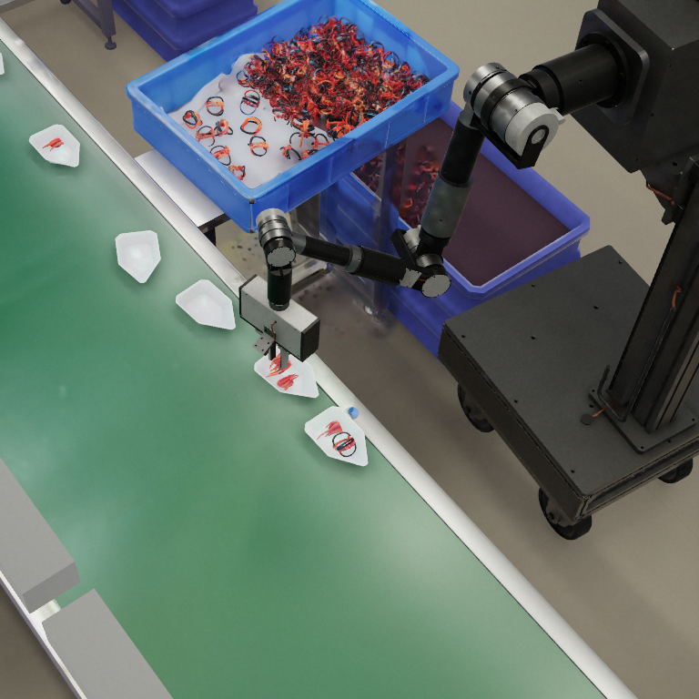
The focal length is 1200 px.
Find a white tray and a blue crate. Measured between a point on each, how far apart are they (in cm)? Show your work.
White tray: at (216, 314), depth ~ 232.1 cm
Blue crate: at (410, 115), depth ~ 258.6 cm
Offset across the image ~ 58.7 cm
Depth offset = 258.6 - 232.1 = 26.5 cm
Distance = sqrt(offset across the image**2 + depth offset**2) = sqrt(58.7**2 + 26.5**2) = 64.4 cm
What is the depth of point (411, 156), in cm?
325.2
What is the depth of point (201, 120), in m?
2.625
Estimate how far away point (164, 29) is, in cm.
375.7
